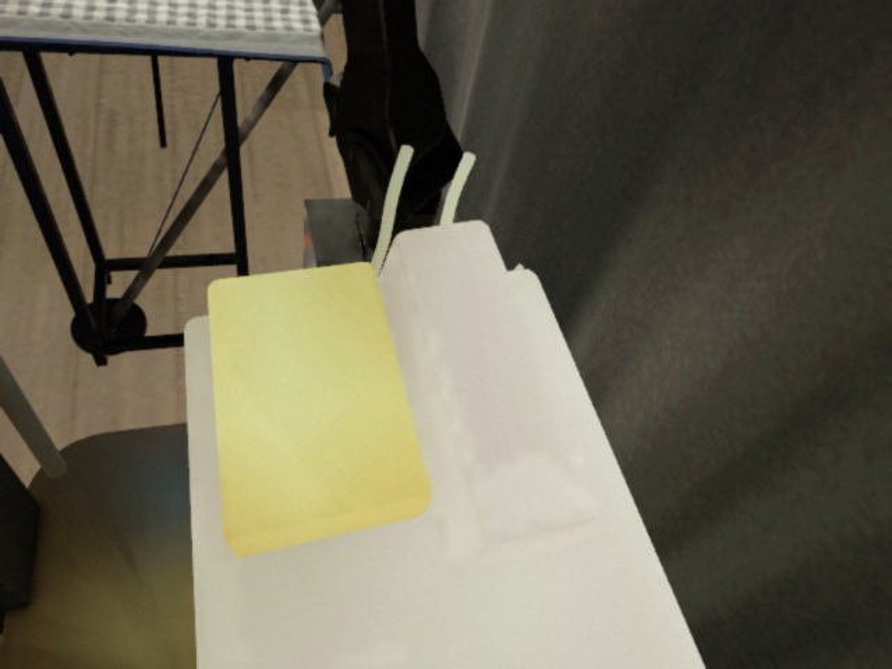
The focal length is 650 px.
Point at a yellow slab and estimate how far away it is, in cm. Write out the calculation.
Pixel: (314, 329)
Edges: (216, 421), (402, 378)
Size in the image = √((402 − 216)² + (421 − 378)²) = 191 px
Actual size ≈ 6.1 cm
Depth = focal length × actual size / size in the image = 650 × 6.1 / 191 = 20.8 cm
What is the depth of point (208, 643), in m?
0.183
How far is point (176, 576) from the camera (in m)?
0.897
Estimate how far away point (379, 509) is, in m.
0.197
